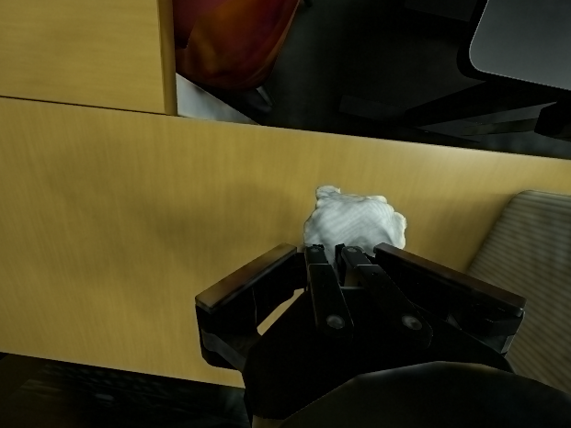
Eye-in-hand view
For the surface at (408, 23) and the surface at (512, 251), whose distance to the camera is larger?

The surface at (408, 23)

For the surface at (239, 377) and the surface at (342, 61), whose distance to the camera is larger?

The surface at (342, 61)

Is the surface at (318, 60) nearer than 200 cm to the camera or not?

Yes

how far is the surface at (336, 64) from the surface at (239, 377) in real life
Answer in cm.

107.2 cm

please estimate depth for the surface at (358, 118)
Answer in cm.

90.8 cm

